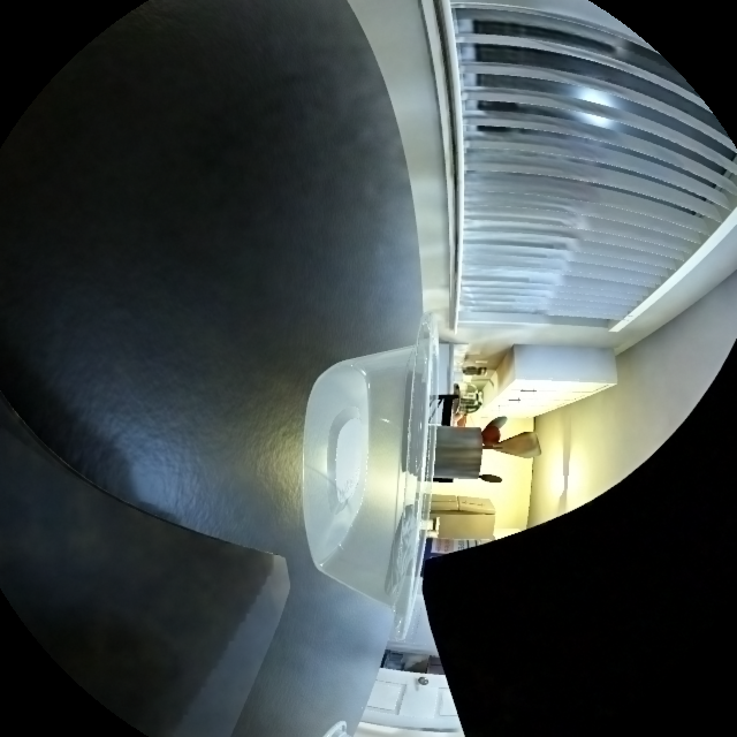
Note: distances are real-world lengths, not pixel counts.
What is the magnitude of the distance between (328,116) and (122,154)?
14.4 centimetres

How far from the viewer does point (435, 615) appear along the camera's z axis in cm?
4.7

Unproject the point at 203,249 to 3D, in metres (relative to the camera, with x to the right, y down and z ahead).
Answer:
(-0.044, -0.031, 0.065)

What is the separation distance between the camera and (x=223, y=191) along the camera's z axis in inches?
2.70

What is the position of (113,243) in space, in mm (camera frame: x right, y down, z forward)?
(-51, -25, 39)

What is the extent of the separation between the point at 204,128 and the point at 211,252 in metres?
0.038

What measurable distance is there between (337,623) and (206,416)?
21.0 centimetres

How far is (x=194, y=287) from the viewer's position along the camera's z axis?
2.52 inches

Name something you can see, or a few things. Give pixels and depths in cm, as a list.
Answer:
- clear lunchbox (351, 407): 11.6 cm
- brown wooden spatula (527, 442): 58.6 cm

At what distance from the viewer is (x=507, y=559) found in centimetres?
2.6

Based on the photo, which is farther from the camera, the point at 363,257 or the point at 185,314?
the point at 363,257

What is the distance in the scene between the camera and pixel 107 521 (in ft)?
0.054

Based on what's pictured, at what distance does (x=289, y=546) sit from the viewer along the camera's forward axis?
0.111m

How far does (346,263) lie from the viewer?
0.576ft

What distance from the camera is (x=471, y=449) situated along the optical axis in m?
0.630

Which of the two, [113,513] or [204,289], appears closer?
[113,513]

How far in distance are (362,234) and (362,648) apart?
445 mm

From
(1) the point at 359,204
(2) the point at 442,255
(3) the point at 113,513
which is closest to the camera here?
(3) the point at 113,513
